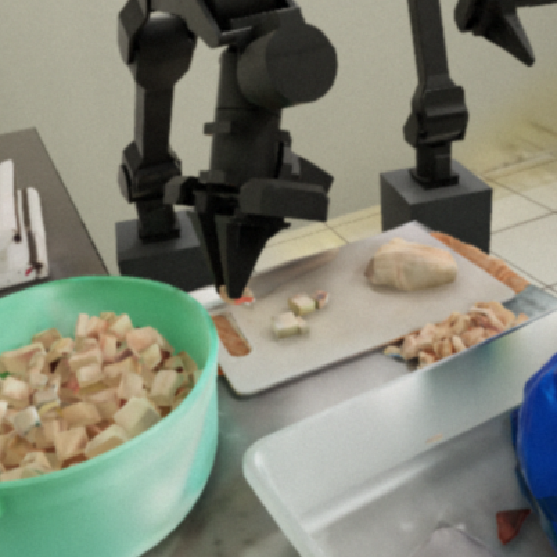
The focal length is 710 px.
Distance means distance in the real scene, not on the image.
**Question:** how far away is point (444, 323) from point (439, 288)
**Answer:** 97 mm

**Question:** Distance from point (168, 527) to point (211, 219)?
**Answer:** 256 mm

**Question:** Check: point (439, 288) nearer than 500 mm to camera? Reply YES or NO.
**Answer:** NO

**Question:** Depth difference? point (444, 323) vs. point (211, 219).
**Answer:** 192 mm

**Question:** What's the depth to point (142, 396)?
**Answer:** 609 mm

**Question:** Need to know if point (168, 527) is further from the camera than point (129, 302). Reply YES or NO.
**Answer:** NO

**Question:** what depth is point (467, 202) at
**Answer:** 1130 mm

